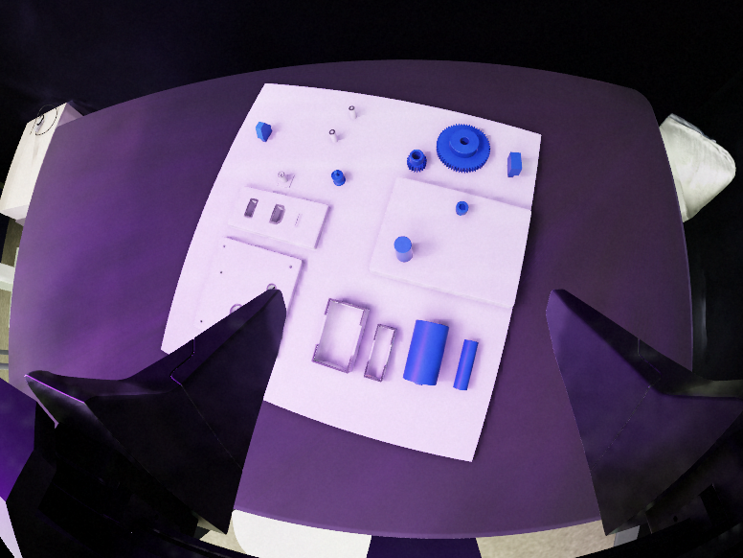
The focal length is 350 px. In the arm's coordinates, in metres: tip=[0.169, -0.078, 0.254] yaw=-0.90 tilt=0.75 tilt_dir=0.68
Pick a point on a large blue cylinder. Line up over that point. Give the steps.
Large blue cylinder: pixel (424, 345)
Where the gripper would land: (418, 326)
Gap right in the image ≈ 0.006 m
Gap up in the image ≈ -0.017 m
Image right, in the arm's axes = (cos(yaw), sin(yaw)) = (cos(-0.90), sin(-0.90)) = (0.622, -0.783)
Image up, in the arm's axes = (-sin(yaw), cos(yaw)) = (0.783, 0.622)
Move = gap right × image right + gap up × image up = 0.006 × (0.622, -0.783) + (-0.017) × (0.783, 0.622) = (-0.010, -0.015) m
Target = tip + move = (0.169, -0.078) + (-0.010, -0.015) = (0.159, -0.093) m
Distance to move = √((-0.010)² + (-0.015)²) = 0.018 m
Lined up to begin with (within 0.02 m)? 0.018 < 0.02, so yes
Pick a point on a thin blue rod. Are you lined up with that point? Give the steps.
Thin blue rod: pixel (468, 364)
Where the gripper would land: (418, 326)
Gap right in the image ≈ 0.048 m
Gap up in the image ≈ -0.037 m
Image right, in the arm's axes = (cos(yaw), sin(yaw)) = (cos(-0.90), sin(-0.90)) = (0.622, -0.783)
Image up, in the arm's axes = (-sin(yaw), cos(yaw)) = (0.783, 0.622)
Move = gap right × image right + gap up × image up = 0.048 × (0.622, -0.783) + (-0.037) × (0.783, 0.622) = (0.001, -0.061) m
Target = tip + move = (0.169, -0.078) + (0.001, -0.061) = (0.170, -0.139) m
Distance to move = √(0.001² + (-0.061)²) = 0.061 m
Lined up (within 0.02 m)? 0.061 ≥ 0.02, so no
